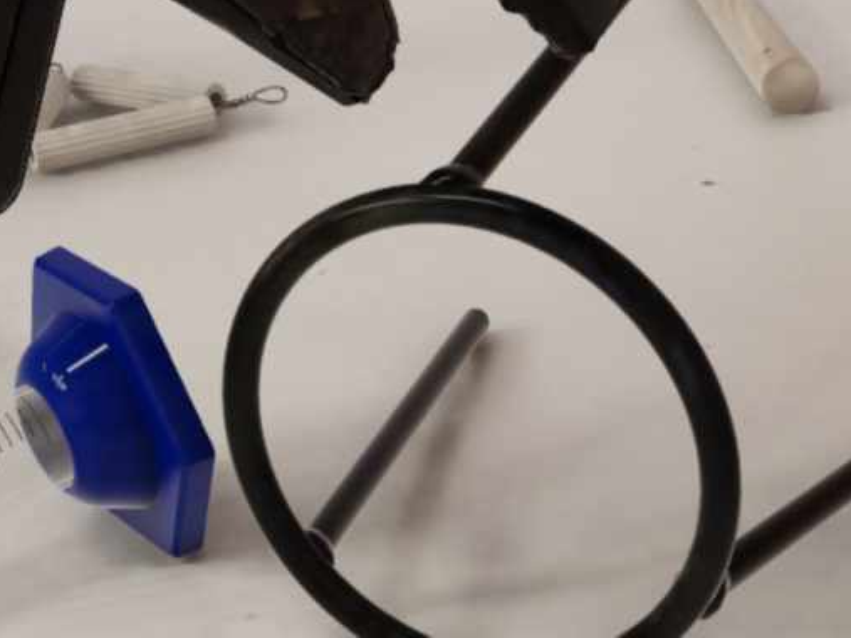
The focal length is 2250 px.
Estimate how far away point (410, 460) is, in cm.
42.1
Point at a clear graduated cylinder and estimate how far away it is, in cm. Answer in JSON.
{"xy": [81, 361], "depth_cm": 38.0}
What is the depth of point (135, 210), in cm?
56.3
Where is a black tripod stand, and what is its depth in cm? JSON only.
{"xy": [715, 447], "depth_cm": 31.0}
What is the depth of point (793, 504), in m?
0.351
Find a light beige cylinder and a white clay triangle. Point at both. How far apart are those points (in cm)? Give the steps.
Light beige cylinder: at (744, 31), depth ≈ 60.8 cm
White clay triangle: at (163, 121), depth ≈ 60.1 cm
Gap across the image ≈ 15.9 cm
Depth gap = 60.8 - 60.1 = 0.7 cm
Total distance = sqrt(gap across the image^2 + depth gap^2) = sqrt(15.9^2 + 0.7^2) = 15.9 cm
